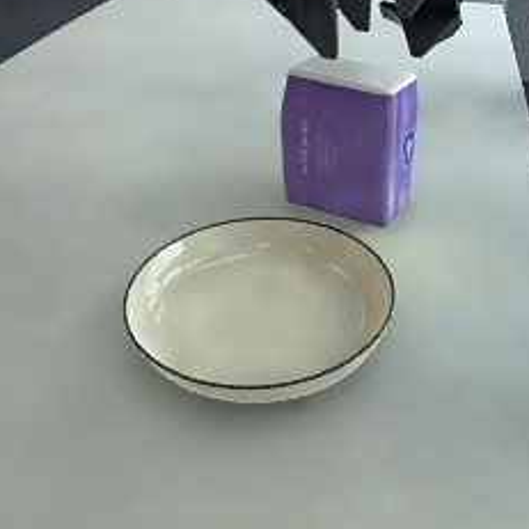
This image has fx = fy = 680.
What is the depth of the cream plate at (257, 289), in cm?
45.3
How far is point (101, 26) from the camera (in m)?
1.133
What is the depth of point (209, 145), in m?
0.708
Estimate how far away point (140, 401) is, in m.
0.392
